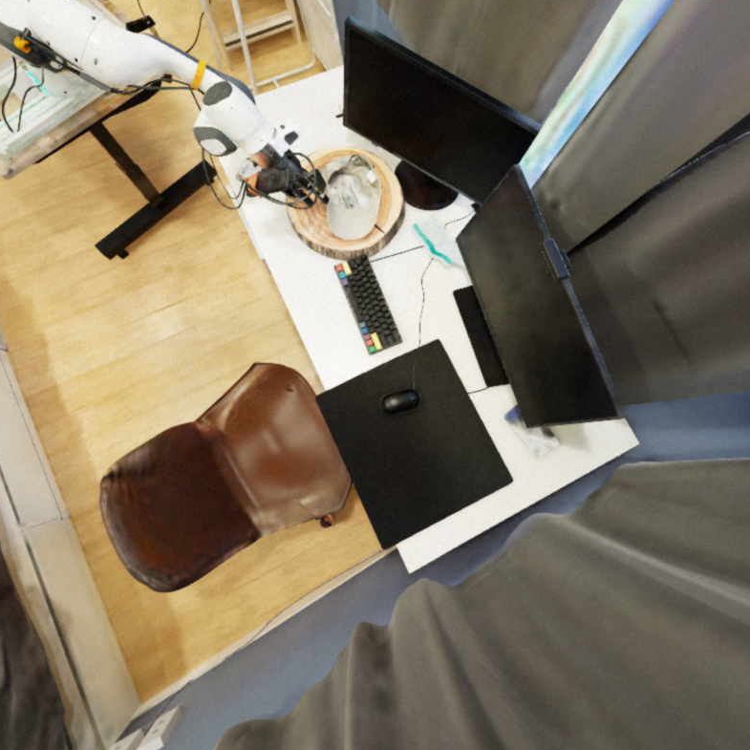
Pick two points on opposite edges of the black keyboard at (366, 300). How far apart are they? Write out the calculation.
Real size ≈ 28.6 cm
Edges: (350, 259), (386, 349)
Apparent size = √((386 − 350)² + (349 − 259)²) = 97 px
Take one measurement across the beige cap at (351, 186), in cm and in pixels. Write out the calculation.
Real size ≈ 25.3 cm
Edges: (347, 154), (358, 238)
Apparent size = √((358 − 347)² + (238 − 154)²) = 85 px
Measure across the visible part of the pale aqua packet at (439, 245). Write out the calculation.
Real size ≈ 17.8 cm
Edges: (422, 220), (454, 267)
Apparent size = √((454 − 422)² + (267 − 220)²) = 57 px
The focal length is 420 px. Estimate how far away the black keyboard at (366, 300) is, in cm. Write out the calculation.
Depth = focal length × real size / apparent size = 420 × 28.6 / 97 = 123.8 cm
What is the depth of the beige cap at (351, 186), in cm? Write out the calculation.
Depth = focal length × real size / apparent size = 420 × 25.3 / 85 = 125.0 cm
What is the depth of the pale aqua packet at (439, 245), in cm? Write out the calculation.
Depth = focal length × real size / apparent size = 420 × 17.8 / 57 = 131.2 cm
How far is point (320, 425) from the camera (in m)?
1.45
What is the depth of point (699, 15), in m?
0.51
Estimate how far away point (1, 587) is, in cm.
126.5
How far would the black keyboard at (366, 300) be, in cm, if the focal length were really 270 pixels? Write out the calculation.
Depth = focal length × real size / apparent size = 270 × 28.6 / 97 = 79.6 cm
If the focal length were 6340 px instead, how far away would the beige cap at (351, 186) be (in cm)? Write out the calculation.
Depth = focal length × real size / apparent size = 6340 × 25.3 / 85 = 1887.1 cm
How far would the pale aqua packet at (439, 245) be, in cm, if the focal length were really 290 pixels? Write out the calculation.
Depth = focal length × real size / apparent size = 290 × 17.8 / 57 = 90.6 cm
